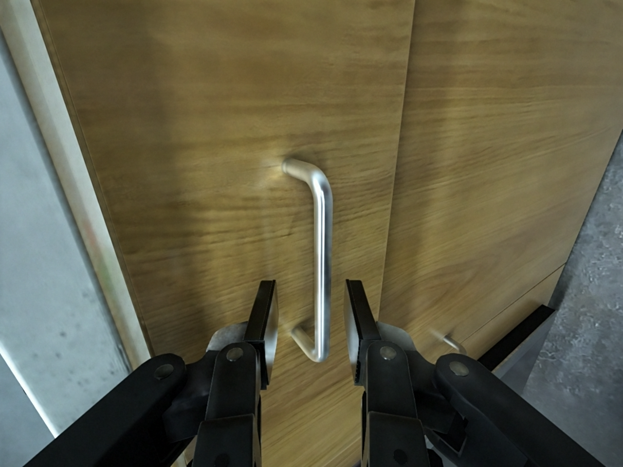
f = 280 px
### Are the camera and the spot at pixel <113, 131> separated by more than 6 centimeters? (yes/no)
Yes

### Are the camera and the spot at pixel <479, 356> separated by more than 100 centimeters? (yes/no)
No

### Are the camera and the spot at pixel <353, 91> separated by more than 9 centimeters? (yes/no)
Yes

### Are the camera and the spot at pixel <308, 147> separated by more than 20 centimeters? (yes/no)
No

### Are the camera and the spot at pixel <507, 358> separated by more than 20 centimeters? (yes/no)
Yes

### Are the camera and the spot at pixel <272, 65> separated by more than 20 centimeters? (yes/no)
No

